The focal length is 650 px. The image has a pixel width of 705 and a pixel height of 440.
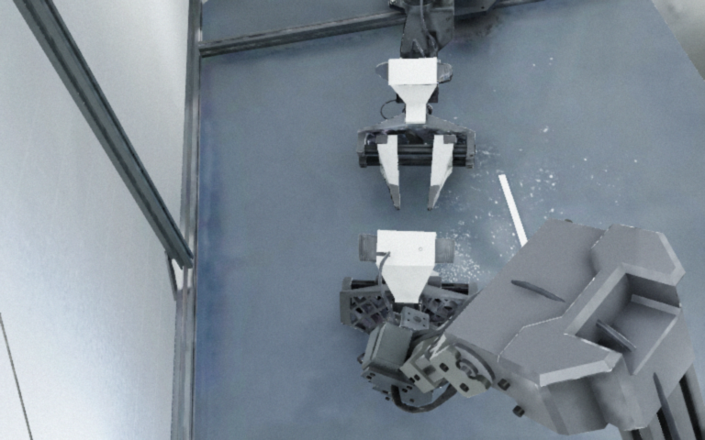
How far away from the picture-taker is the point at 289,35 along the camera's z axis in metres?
1.07

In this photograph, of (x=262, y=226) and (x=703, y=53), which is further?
(x=703, y=53)

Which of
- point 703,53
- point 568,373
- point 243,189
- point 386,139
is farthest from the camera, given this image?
point 703,53

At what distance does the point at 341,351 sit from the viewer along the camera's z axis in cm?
75.8

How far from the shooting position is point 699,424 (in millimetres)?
318

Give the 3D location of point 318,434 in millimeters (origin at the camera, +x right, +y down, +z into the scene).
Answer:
(-36, 231, 706)

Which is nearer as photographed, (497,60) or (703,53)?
(497,60)

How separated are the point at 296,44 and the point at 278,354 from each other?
55.0 centimetres

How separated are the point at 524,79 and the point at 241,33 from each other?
0.48 m

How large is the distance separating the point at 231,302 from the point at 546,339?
58.1 centimetres

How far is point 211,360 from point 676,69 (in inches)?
30.45

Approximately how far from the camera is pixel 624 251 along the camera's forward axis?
0.30m

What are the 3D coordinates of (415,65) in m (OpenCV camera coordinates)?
(0.073, -0.181, 0.764)

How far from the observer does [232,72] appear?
1.06 metres

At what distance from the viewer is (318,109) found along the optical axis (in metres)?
0.99

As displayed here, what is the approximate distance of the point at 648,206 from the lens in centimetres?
82.9

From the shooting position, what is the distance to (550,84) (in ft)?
3.18

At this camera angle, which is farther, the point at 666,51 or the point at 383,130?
the point at 666,51

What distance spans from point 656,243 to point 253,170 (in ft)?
2.30

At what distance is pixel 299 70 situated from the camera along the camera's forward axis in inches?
41.15

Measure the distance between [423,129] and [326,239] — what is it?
189mm

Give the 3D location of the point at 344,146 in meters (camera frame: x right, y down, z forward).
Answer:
(-0.011, -0.106, 0.941)

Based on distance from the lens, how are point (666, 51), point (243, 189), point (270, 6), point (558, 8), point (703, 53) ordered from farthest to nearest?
point (703, 53) > point (270, 6) > point (558, 8) > point (666, 51) > point (243, 189)
